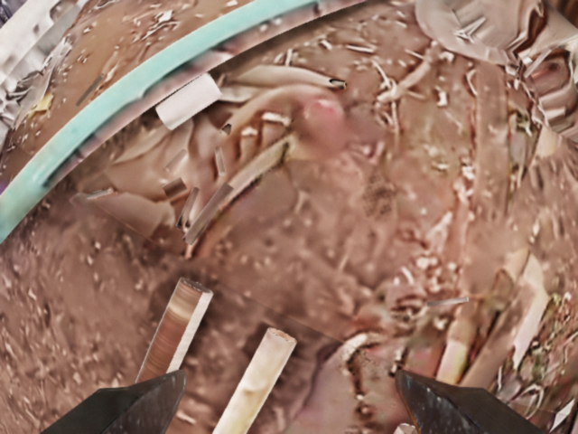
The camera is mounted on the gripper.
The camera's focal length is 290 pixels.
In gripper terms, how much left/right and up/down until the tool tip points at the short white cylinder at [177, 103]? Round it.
Left: 3 in; up: 5 in.
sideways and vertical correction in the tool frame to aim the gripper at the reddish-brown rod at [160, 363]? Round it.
Left: 3 in; down: 1 in.
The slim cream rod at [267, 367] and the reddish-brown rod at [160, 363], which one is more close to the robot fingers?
The slim cream rod.
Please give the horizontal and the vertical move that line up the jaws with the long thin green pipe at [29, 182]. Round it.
Left: 8 in; up: 3 in.
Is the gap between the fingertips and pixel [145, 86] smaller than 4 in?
No.
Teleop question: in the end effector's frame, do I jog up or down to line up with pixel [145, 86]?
Up.
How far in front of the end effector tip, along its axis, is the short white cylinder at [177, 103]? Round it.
3 in.
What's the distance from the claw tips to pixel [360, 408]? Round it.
4 in.
